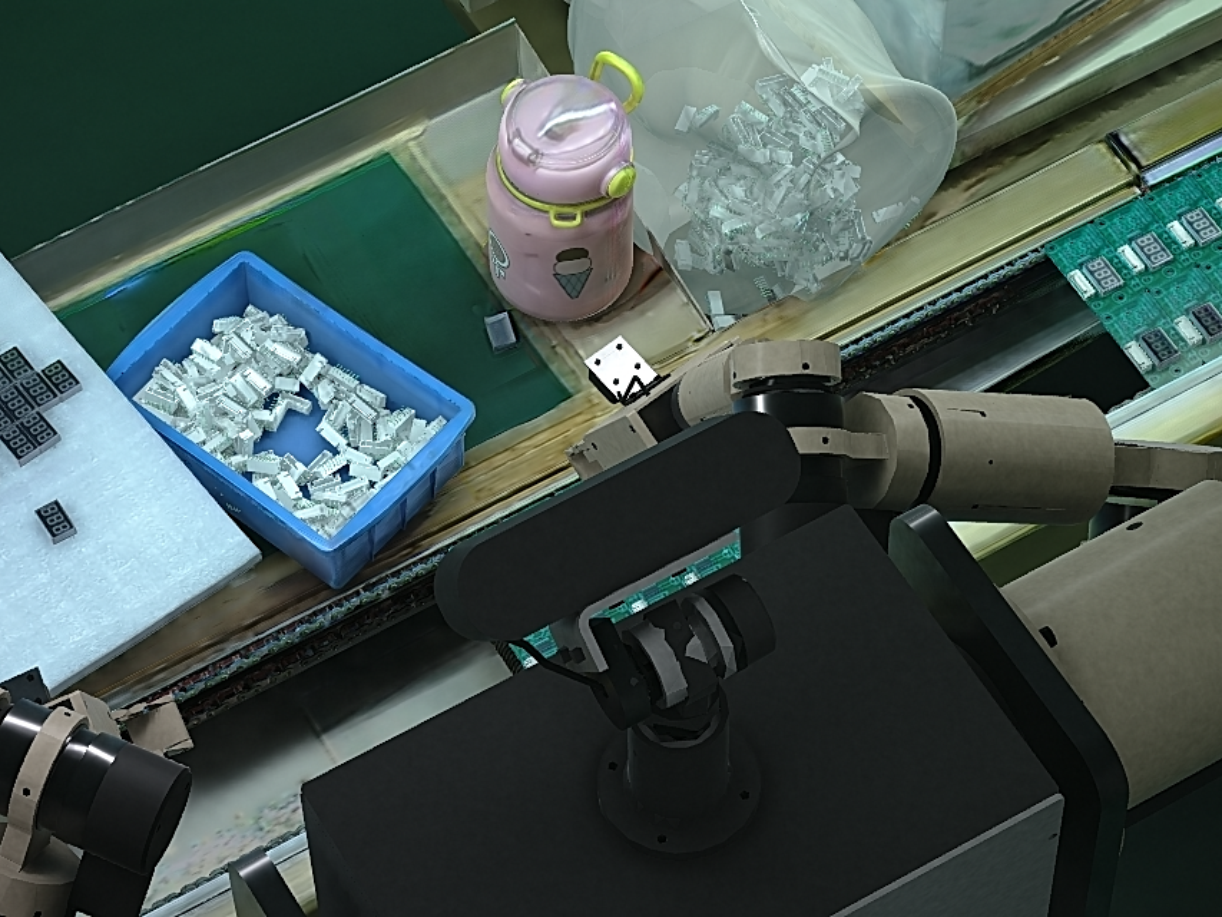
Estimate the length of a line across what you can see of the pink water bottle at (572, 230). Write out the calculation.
Actual size ~ 8.8 cm
Opposite edges: (488, 230), (632, 230)
Apparent size = 632 - 488 = 144 px
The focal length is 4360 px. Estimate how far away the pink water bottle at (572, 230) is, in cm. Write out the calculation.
Depth = focal length * actual size / apparent size = 4360 * 8.8 / 144 = 266.4 cm
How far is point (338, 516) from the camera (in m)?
2.599
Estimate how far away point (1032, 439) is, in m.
2.295
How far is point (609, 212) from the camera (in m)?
2.612
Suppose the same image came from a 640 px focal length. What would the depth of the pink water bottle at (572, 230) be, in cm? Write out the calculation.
Depth = focal length * actual size / apparent size = 640 * 8.8 / 144 = 39.1 cm
